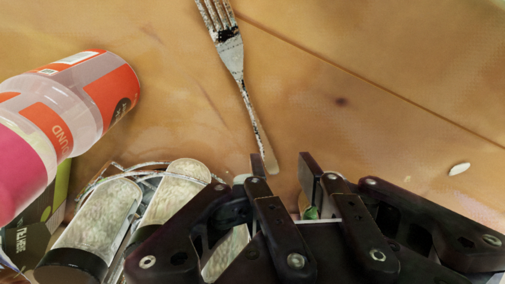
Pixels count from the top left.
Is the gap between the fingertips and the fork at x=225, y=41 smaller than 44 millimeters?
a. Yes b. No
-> b
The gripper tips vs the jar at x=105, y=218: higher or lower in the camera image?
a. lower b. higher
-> b
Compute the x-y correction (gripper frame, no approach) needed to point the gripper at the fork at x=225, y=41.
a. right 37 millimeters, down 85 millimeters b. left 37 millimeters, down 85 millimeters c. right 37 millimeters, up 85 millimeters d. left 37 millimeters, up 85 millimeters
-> d
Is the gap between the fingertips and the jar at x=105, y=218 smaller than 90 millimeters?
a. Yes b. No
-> b
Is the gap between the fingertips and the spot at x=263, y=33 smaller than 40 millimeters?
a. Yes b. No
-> b
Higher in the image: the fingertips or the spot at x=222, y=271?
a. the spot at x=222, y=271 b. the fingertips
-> b
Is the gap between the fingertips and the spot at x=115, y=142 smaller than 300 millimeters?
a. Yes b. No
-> a
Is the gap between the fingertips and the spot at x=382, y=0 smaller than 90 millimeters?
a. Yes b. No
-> b
